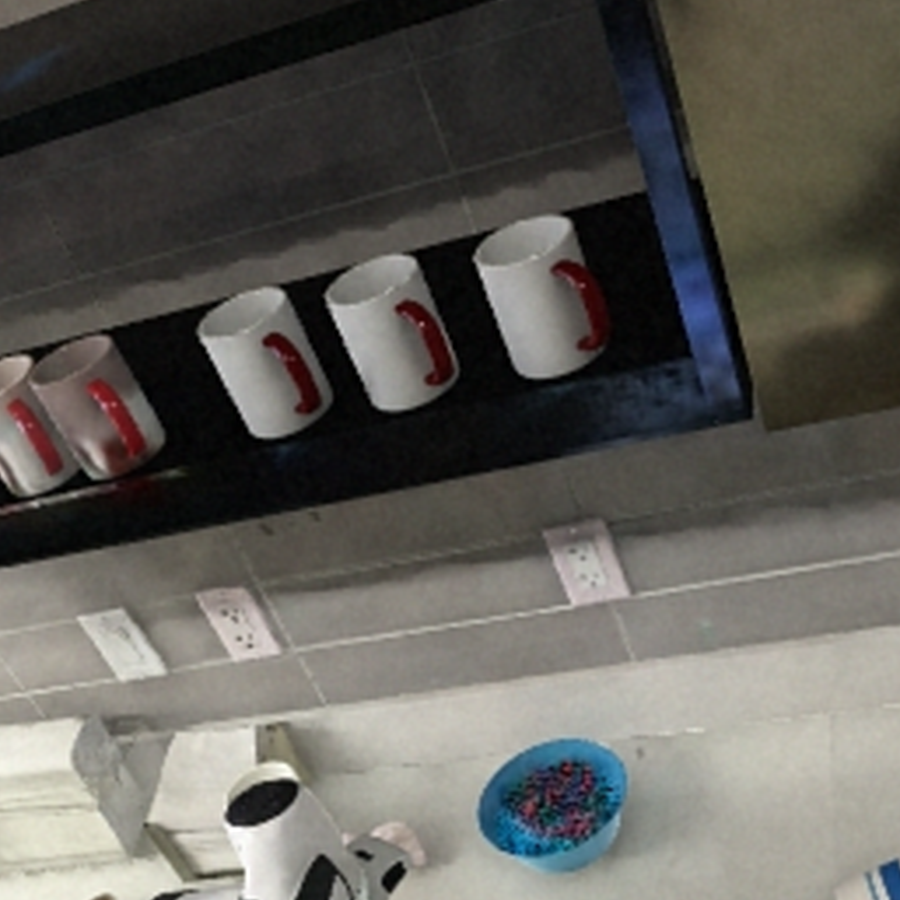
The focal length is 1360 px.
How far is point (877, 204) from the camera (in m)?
0.845
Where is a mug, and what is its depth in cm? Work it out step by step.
Position in the image: (523, 288)
Edge pixels: (517, 221), (573, 371)
Size in the image = sqrt((573 - 517)^2 + (371 - 221)^2) = 160 px
Real size: about 11.9 cm
Distance from the camera = focal length * real size / size in the image = 1360 * 11.9 / 160 = 101.2 cm
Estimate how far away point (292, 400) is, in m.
1.061
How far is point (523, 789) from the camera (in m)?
1.584
